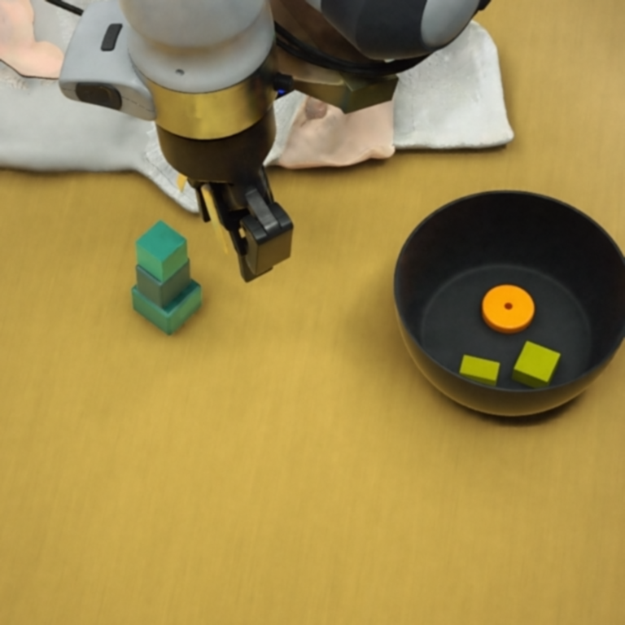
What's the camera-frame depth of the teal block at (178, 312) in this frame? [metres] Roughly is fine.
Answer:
1.6 meters.
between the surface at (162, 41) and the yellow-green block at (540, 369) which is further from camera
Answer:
The yellow-green block at (540, 369).
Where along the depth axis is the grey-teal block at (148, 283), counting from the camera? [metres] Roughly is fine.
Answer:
1.5 meters.
